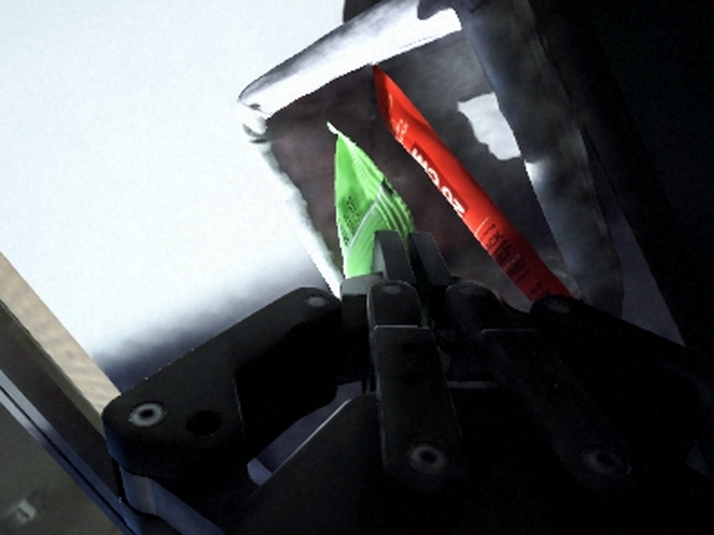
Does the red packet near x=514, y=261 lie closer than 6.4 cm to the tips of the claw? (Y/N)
N
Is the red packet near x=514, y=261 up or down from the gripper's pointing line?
down
